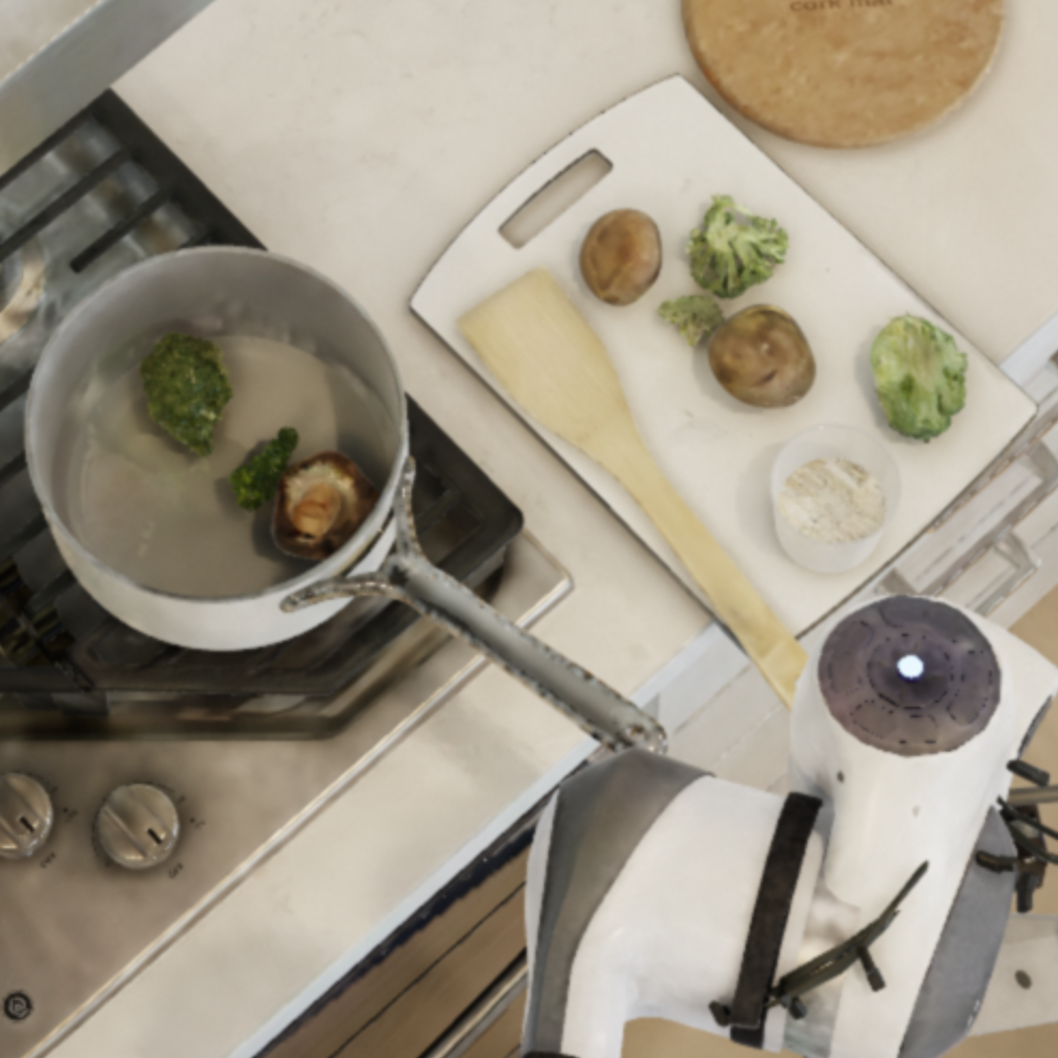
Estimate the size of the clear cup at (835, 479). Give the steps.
True size ≈ 8.4 cm
Opposite edges: (835, 421), (835, 571)
Size in pixels = 571 - 421 = 150 px
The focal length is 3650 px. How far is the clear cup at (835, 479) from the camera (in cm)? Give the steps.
Depth = focal length * true size / size in pixels = 3650 * 8.4 / 150 = 204.4 cm
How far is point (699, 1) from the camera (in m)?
2.131
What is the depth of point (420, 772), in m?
1.973
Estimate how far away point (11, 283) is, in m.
2.123
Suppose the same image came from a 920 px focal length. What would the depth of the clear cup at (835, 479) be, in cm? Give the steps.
Depth = focal length * true size / size in pixels = 920 * 8.4 / 150 = 51.5 cm
